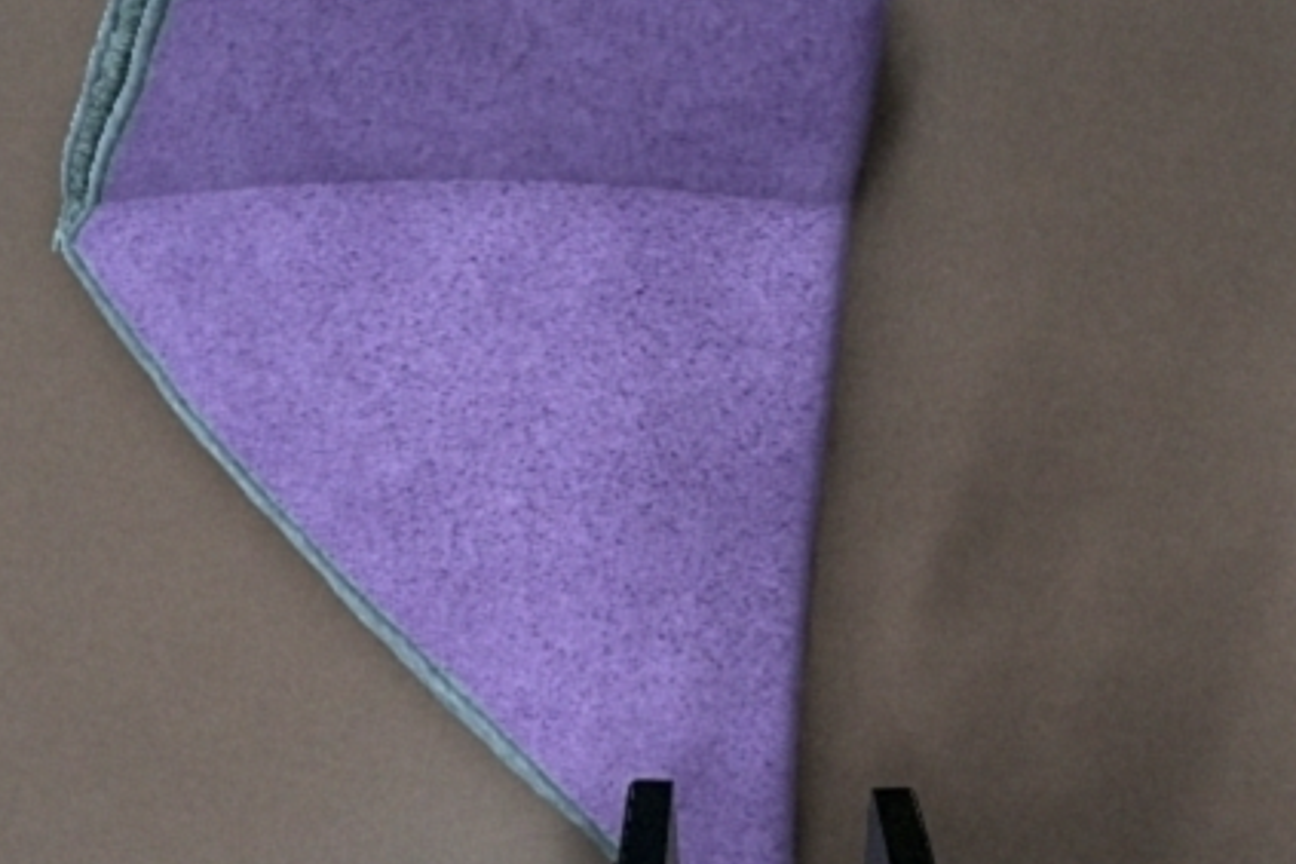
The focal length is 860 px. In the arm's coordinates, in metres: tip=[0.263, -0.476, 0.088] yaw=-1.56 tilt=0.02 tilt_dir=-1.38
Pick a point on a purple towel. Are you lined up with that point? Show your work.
Purple towel: pixel (476, 372)
Where the gripper would land: (775, 782)
Offset right in the picture ≈ -0.052 m
Offset up in the picture ≈ 0.077 m
Picture right, in the arm's axes = (cos(yaw), sin(yaw)) = (cos(-1.56), sin(-1.56)) = (0.011, -1.000)
Picture up, in the arm's axes = (-sin(yaw), cos(yaw)) = (1.000, 0.011)
Move = offset right * picture right + offset up * picture up = -0.052 * (0.011, -1.000) + 0.077 * (1.000, 0.011) = (0.076, 0.053) m
Goal = tip + move = (0.263, -0.476) + (0.076, 0.053) = (0.339, -0.423) m
Distance to move = sqrt(0.076^2 + 0.053^2) = 0.093 m
Lined up (within 0.02 m)? 0.093 >= 0.02, so no
